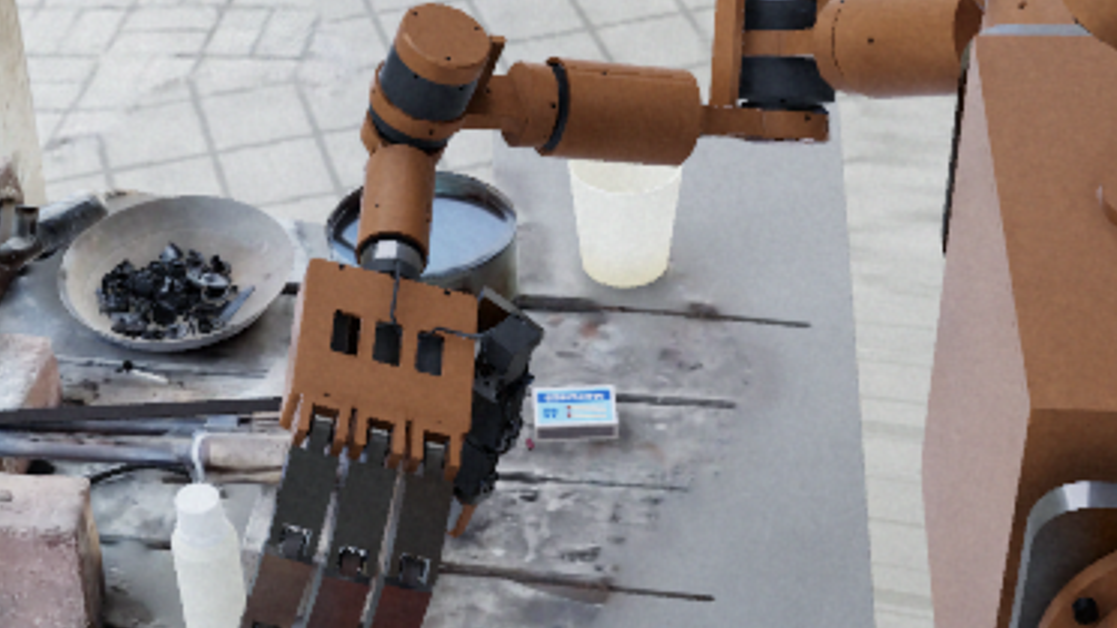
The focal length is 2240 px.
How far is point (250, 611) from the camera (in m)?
1.40
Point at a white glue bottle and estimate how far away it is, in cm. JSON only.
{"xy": [205, 590], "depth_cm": 157.3}
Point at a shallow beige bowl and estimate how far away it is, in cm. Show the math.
Position in the image: (250, 244)
Opposite edges: (57, 273), (290, 273)
Size in the image = 290 − 57 = 233 px
Physical size ≈ 20.3 cm
Depth = focal length × physical size ÷ size in the image = 2240 × 20.3 ÷ 233 = 195.2 cm
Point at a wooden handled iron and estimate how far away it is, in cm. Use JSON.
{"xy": [220, 461], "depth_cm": 164.2}
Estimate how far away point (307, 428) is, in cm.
137.4
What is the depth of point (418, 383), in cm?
143.0
